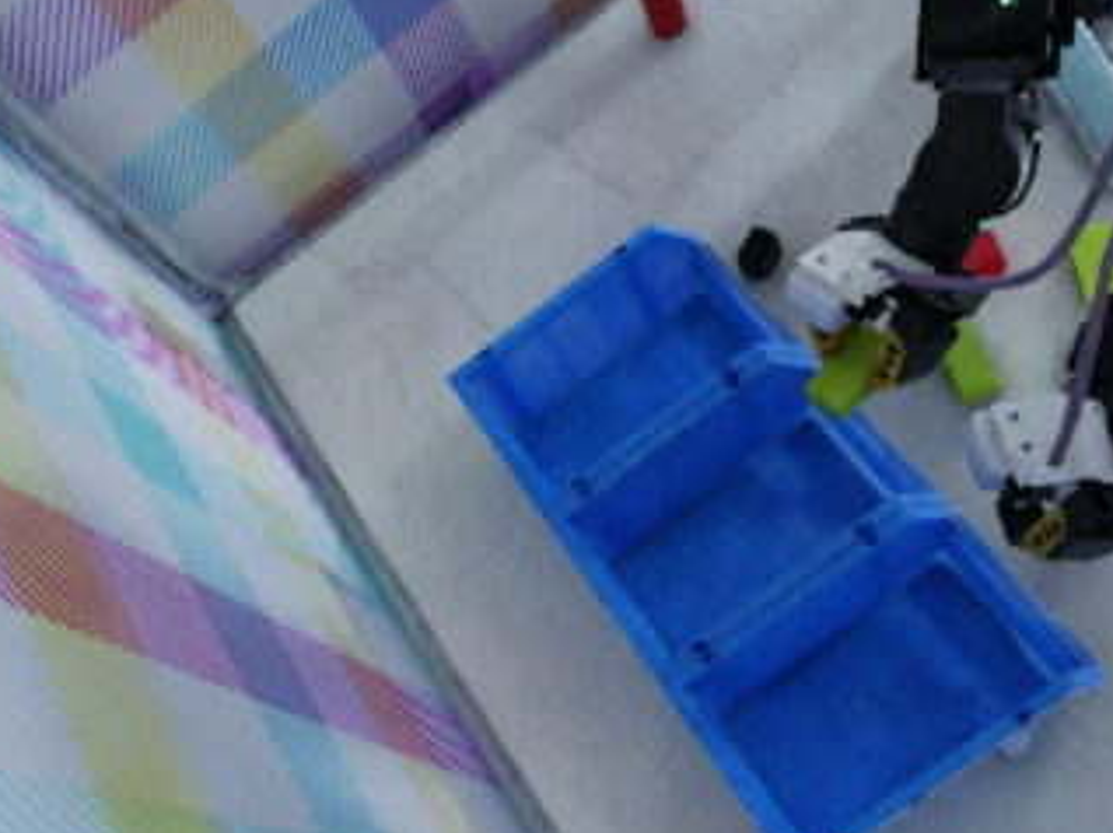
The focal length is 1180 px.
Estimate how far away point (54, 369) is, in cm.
71.1
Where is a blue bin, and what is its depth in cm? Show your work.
Pixel: (848, 754)
Edge pixels: (735, 794), (1025, 585)
Apparent size = √((1025 − 735)² + (794 − 585)²) = 357 px
True size ≈ 23.4 cm
Depth = focal length × true size ÷ apparent size = 1180 × 23.4 ÷ 357 = 77.3 cm
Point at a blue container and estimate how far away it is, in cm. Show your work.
Pixel: (803, 498)
Edge pixels: (602, 601), (867, 419)
Apparent size = √((867 − 602)² + (601 − 419)²) = 321 px
True size ≈ 23.7 cm
Depth = focal length × true size ÷ apparent size = 1180 × 23.7 ÷ 321 = 87.1 cm
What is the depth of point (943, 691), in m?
0.83
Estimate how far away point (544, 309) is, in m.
0.93
